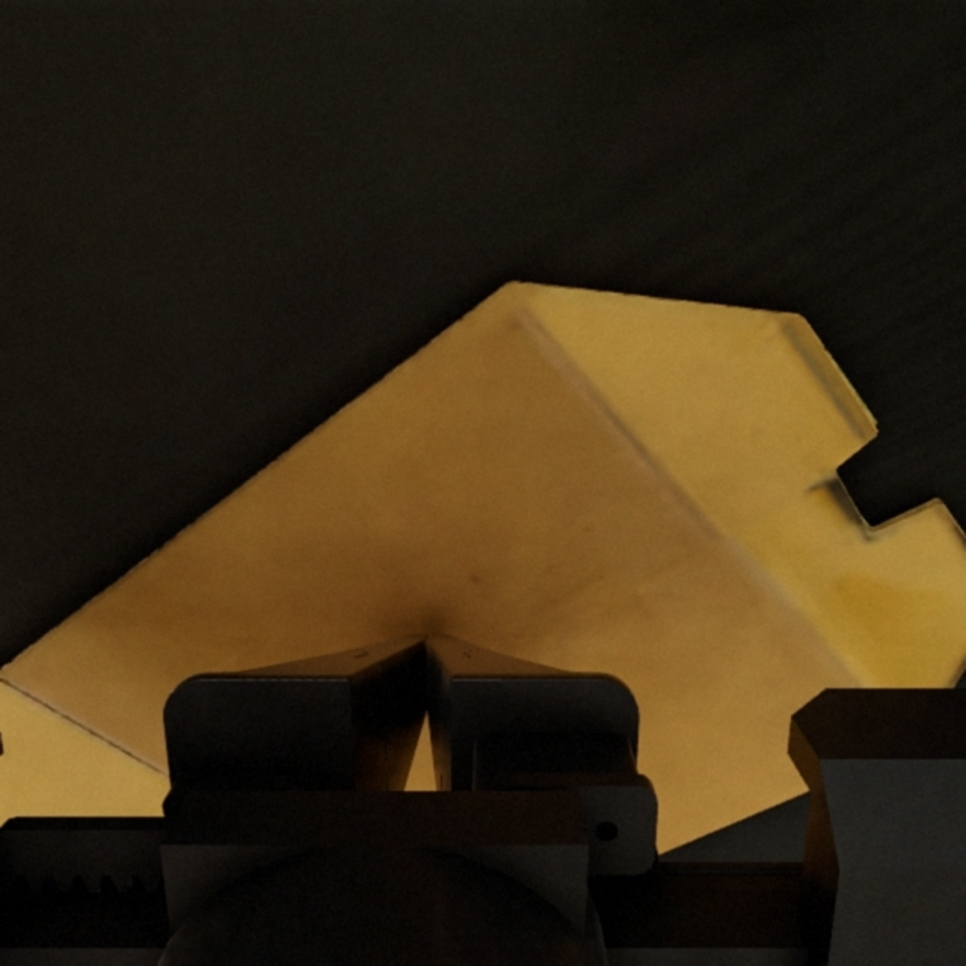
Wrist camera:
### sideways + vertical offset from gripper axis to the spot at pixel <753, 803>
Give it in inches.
right 3.5 inches and down 2.4 inches

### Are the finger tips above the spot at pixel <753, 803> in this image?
yes

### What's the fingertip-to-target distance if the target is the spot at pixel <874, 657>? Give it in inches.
around 4.3 inches

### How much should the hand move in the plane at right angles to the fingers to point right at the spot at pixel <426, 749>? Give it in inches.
left 0.1 inches and down 1.5 inches

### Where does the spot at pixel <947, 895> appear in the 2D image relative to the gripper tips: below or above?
below

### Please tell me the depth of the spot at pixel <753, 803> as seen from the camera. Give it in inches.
around 9.8 inches

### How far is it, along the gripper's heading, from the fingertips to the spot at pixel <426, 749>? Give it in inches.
around 0.7 inches

